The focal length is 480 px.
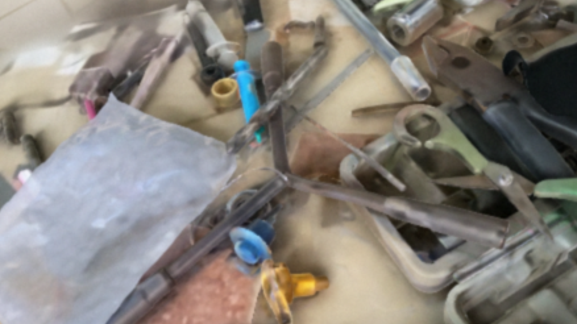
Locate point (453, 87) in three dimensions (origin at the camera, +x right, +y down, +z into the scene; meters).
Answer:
(0.105, -0.047, 0.304)

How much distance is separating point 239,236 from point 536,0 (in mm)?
296

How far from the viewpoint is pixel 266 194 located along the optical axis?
0.293 m

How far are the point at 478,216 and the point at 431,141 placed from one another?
0.060 m

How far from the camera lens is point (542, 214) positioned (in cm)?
24.9

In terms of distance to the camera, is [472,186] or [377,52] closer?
[472,186]

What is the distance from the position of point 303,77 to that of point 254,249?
0.480 feet

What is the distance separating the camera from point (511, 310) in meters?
0.235

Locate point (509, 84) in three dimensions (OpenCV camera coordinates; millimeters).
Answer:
(134, -47, 289)

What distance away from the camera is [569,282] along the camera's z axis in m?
0.234

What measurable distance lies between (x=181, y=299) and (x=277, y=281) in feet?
0.220

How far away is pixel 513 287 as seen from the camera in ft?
0.787

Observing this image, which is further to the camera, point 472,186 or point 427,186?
point 427,186

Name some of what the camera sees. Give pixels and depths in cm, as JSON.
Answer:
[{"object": "blue plastic valve", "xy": [248, 237], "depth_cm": 27.3}, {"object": "long metal bar", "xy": [416, 86], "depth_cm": 32.9}, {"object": "silver socket", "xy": [412, 15], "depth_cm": 36.4}]

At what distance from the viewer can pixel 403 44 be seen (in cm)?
37.5

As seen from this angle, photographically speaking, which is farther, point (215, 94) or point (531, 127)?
point (215, 94)

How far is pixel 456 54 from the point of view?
1.036 ft

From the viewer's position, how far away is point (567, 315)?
0.227 meters
